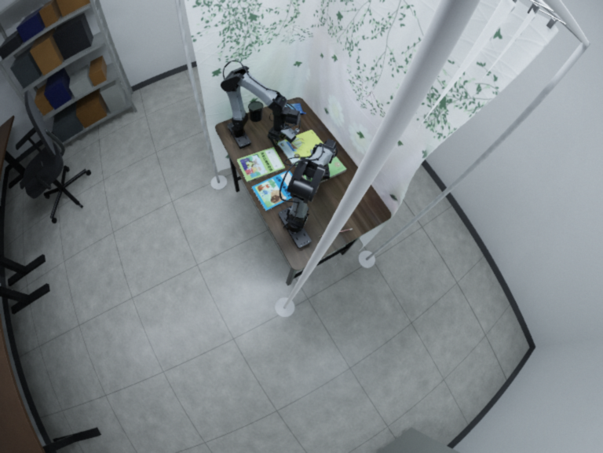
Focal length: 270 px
1. Check if the spot at pixel (353, 117) is closer to camera than the green cartoon book located at (261, 165). Reply YES or NO.
YES
2. Is the spot at pixel (309, 84) or the curtain located at (505, 9) the nearer one? Use a full sentence.
Of the curtain located at (505, 9) and the spot at pixel (309, 84), the one nearer the lens is the curtain located at (505, 9).
3. Work out how far the spot at pixel (163, 204) is from the camera's viewpoint. Roughly is fine. Use a full sentence.
The distance from the camera to the spot at pixel (163, 204) is 2.0 meters.
4. How far off is the spot at pixel (397, 281) from whoever took this picture? Roughly is fine. Use a full sentence.
The depth of the spot at pixel (397, 281) is 2.0 meters.
5. Which is the more distant of the spot at pixel (310, 44) and the spot at pixel (308, 395)? Use a full sentence.
As for the spot at pixel (310, 44) and the spot at pixel (308, 395), the farther away is the spot at pixel (308, 395).
